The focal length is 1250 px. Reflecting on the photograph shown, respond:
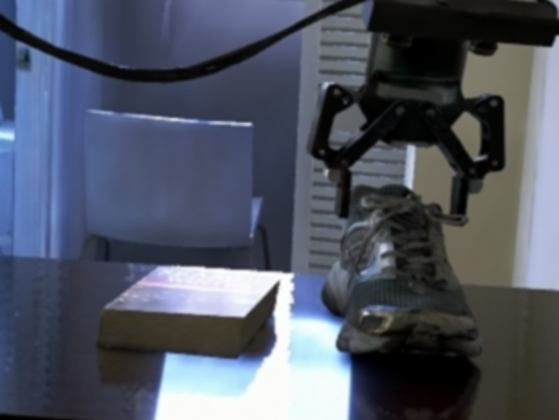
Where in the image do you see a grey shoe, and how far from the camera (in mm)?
(417, 307), 866 mm

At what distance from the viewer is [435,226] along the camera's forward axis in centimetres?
98.2

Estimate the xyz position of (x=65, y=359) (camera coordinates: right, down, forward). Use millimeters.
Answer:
(-152, 106, 881)

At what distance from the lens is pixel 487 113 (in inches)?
38.68

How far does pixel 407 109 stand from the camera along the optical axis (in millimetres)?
975

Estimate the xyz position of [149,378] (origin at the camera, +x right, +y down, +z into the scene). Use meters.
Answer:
(-0.088, 0.115, 0.844)

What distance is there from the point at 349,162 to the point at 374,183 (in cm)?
173.4

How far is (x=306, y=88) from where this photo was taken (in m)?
2.709

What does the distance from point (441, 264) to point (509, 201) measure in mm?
1384

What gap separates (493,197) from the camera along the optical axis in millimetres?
2292

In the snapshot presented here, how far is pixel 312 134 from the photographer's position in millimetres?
975

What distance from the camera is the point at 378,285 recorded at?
0.912 m

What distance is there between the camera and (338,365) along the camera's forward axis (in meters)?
0.901

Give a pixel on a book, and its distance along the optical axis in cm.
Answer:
(151, 322), 90.9 cm

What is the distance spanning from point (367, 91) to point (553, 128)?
1.051 meters
